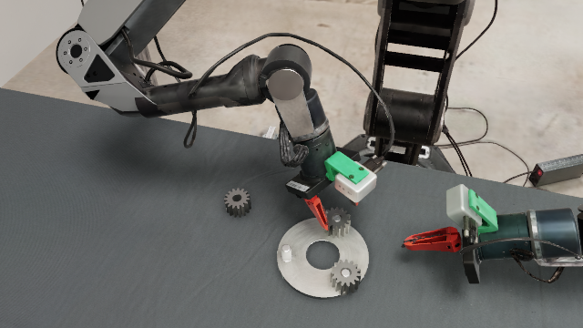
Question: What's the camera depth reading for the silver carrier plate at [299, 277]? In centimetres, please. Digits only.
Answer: 67.1

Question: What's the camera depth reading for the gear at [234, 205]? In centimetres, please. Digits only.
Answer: 74.2

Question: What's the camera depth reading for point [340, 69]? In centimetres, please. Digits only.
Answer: 249.6

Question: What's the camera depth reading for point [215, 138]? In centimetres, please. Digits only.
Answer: 88.3

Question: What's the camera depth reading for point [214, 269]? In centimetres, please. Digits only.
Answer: 69.4

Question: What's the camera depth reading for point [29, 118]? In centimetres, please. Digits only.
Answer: 94.4

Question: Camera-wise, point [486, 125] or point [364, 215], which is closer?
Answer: point [364, 215]

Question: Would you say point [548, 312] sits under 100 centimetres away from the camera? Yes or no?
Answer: yes

